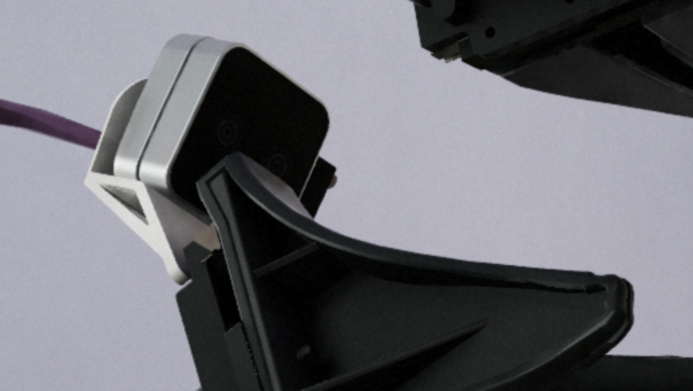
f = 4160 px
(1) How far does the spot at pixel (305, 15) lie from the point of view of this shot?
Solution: Around 1.72 meters
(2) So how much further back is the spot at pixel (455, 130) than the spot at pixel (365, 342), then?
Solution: Around 0.75 meters
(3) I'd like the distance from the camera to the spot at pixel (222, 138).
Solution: Around 1.01 meters
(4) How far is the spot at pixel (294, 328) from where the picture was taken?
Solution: Around 0.94 meters
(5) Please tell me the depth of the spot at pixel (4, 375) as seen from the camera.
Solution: Around 1.59 meters
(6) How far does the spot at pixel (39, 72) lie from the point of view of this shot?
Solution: Around 1.68 meters
